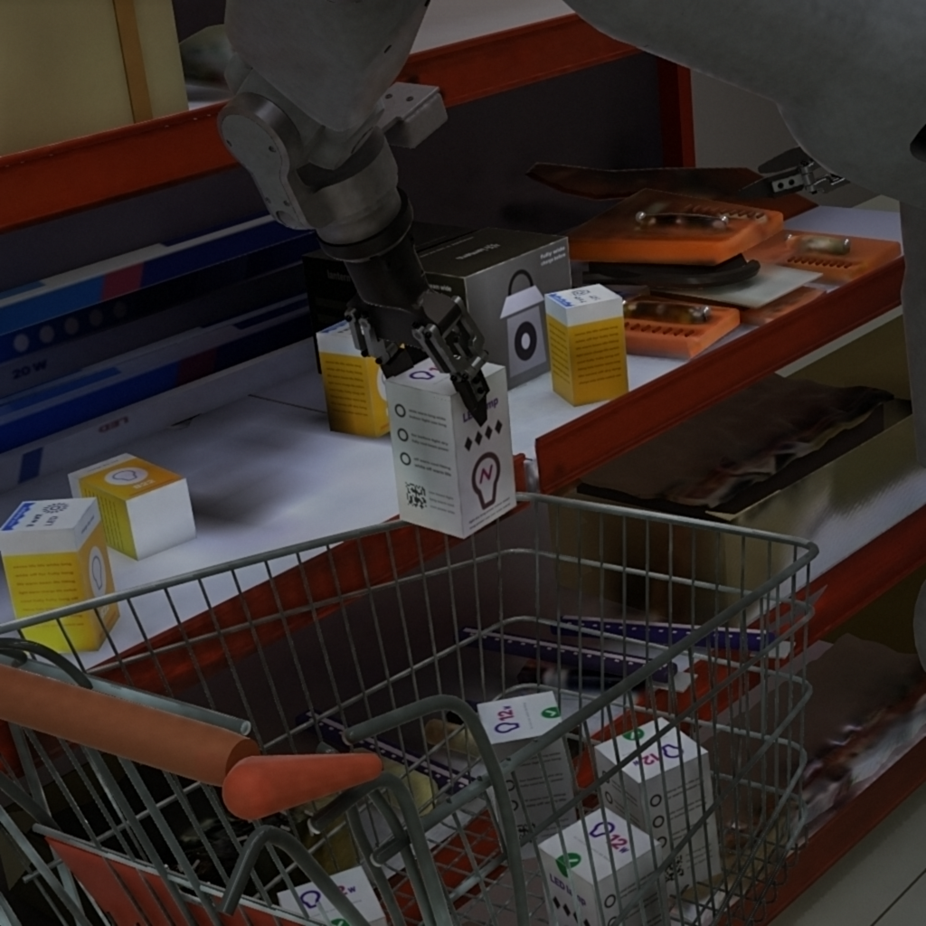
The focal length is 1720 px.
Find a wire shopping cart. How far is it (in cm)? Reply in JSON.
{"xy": [166, 732], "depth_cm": 75.5}
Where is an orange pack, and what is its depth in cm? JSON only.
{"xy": [604, 239], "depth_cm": 189.9}
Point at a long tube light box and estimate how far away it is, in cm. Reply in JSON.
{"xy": [228, 298], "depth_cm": 187.4}
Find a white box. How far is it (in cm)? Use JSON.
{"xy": [462, 492], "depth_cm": 128.6}
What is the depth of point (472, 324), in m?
1.231
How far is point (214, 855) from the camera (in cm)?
97.7
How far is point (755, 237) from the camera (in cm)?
192.8
